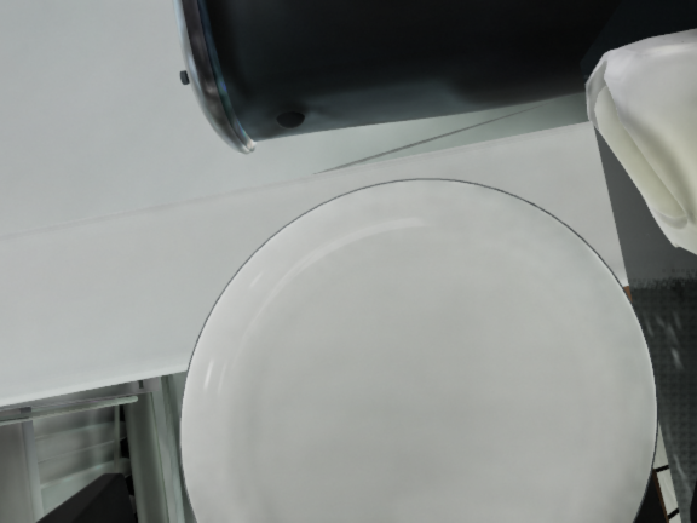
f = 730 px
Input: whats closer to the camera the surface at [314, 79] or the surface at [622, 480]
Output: The surface at [622, 480].
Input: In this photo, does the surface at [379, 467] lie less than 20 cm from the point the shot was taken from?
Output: Yep.
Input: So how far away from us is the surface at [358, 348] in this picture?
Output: 10.5 cm.
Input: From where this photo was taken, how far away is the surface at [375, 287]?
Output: 10.6 cm.
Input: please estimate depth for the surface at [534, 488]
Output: 10.0 cm.
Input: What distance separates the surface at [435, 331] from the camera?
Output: 10.5 cm.
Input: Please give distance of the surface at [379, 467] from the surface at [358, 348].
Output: 1.7 cm.
